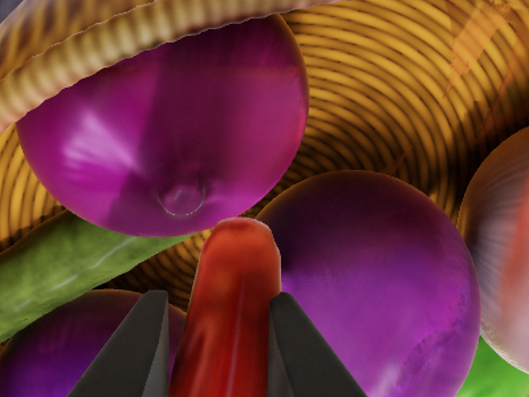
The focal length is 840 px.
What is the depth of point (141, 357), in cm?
9.0
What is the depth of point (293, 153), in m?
0.212
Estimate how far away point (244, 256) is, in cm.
10.6
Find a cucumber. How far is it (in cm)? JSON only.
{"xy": [39, 264], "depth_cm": 25.2}
